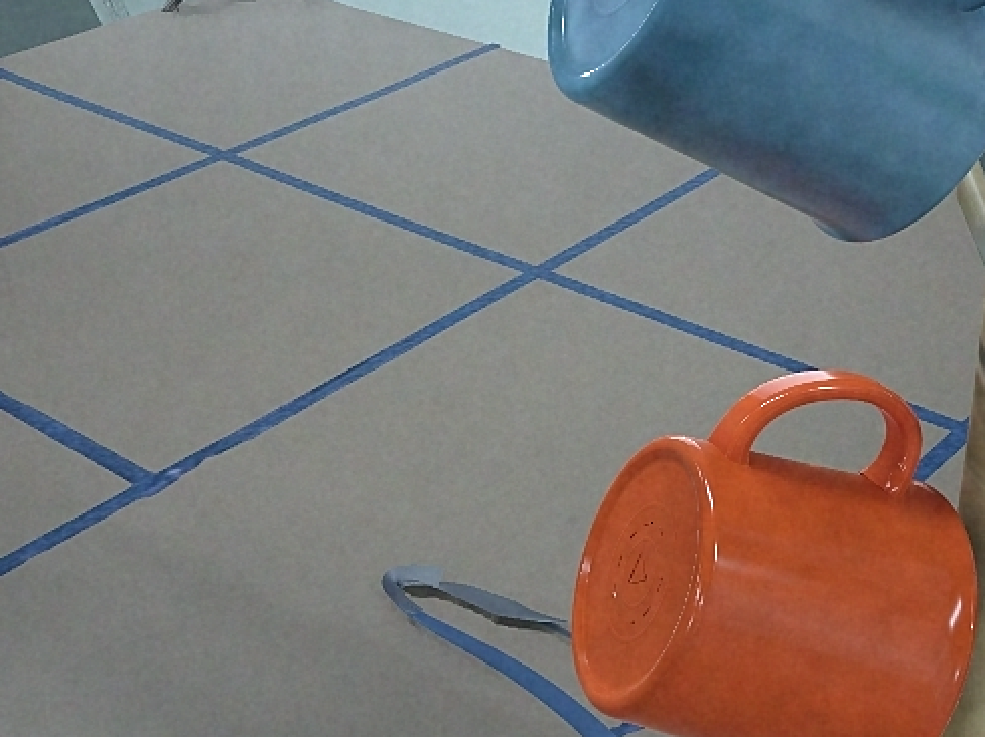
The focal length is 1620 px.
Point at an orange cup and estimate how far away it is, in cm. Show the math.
Position in the image: (865, 657)
Endpoints: (602, 500), (976, 628)
Span in pixels = √((976 − 602)² + (628 − 500)²) = 395 px
Physical span ≈ 9.2 cm
Distance from the camera = focal length × physical span ÷ span in pixels = 1620 × 9.2 ÷ 395 = 37.7 cm
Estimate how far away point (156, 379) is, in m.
0.719
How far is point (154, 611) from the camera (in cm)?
58.0
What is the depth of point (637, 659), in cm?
35.2
